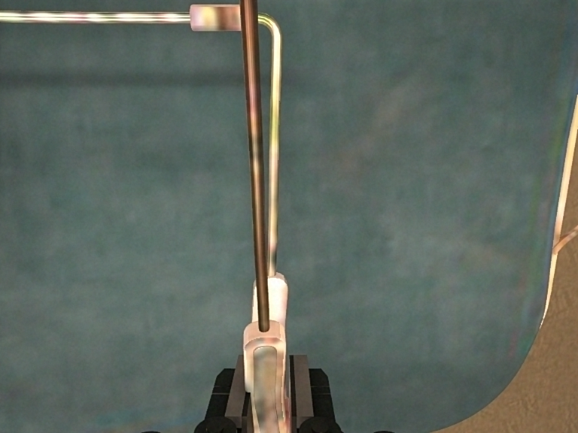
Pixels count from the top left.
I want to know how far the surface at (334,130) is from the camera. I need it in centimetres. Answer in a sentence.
The scene depth at the surface at (334,130) is 19.8 centimetres.

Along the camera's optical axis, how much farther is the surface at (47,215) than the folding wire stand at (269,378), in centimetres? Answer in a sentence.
Along the optical axis, the surface at (47,215) lies beyond the folding wire stand at (269,378) by 5.9 centimetres.

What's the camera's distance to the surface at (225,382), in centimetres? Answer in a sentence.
The surface at (225,382) sits 15.8 centimetres from the camera.

